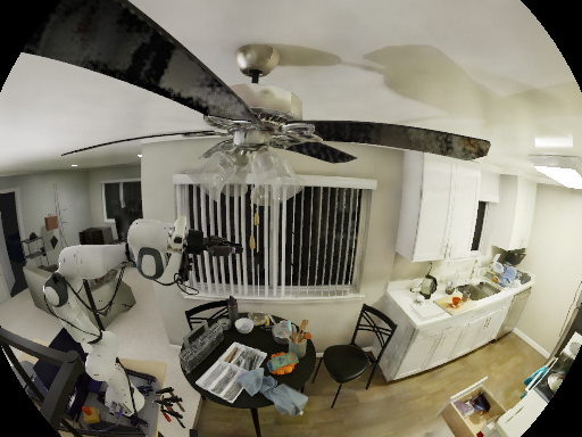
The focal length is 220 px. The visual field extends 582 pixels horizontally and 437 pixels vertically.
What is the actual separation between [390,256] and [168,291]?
2.306 meters

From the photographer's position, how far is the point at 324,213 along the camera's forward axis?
2.034 metres

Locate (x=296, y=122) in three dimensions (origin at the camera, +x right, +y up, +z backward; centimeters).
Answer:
(1.2, 23.0, -48.9)

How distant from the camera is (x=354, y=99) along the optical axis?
2.997 feet

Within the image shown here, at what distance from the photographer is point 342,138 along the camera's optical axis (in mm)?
546

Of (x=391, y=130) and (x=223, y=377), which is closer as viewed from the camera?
(x=391, y=130)

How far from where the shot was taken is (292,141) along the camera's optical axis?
71.9 cm

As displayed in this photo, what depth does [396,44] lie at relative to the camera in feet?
1.362

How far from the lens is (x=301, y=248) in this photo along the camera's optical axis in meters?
2.086

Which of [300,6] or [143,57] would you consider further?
[300,6]

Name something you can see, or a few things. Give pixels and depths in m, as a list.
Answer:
- blue-grey towel (257, 379): 1.119 m
- grey dishwasher cutlery basket (201, 351): 1.263 m
- white cutlery tray (222, 363): 1.266 m
- ceiling fan (172, 69): 0.149 m
- chair (344, 362): 1.621 m

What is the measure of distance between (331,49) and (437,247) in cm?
188.6

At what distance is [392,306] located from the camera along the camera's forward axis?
195.2 centimetres

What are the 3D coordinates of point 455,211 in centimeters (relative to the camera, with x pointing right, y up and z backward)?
(153.6, 6.9, -164.1)

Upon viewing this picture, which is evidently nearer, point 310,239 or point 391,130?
point 391,130

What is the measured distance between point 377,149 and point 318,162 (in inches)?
22.55

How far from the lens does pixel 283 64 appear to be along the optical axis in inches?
24.23

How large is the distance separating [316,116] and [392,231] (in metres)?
1.329
